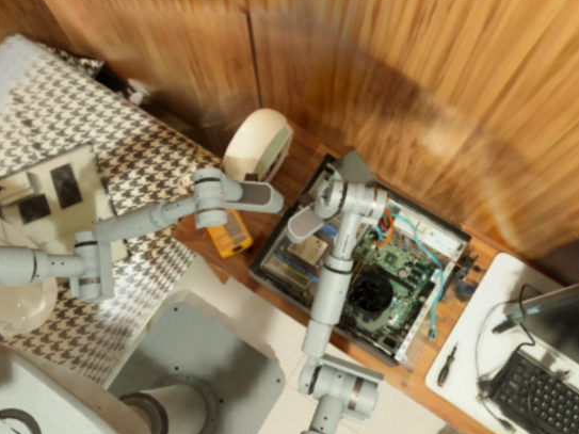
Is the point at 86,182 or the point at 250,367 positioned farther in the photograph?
the point at 250,367

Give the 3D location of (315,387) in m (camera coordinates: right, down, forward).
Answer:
(0.046, 0.307, 0.916)

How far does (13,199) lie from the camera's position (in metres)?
1.520

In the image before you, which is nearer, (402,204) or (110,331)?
(402,204)

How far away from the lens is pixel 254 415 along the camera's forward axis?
167.4 cm

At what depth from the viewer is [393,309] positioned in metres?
1.300

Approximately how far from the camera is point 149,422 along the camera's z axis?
3.777ft

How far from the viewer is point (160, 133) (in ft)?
5.229

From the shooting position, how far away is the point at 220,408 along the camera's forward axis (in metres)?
1.680

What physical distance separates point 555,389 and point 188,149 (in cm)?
117.9

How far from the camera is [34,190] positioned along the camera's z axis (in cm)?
154.1

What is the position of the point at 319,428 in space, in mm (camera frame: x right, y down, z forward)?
(50, 357, 862)

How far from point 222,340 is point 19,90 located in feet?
3.465

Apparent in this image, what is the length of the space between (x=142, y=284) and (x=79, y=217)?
0.276 metres

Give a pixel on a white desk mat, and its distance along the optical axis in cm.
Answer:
(489,351), 127.7 cm

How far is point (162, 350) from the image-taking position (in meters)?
1.737

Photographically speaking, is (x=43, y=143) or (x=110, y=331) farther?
(x=43, y=143)

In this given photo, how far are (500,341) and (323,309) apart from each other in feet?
2.034
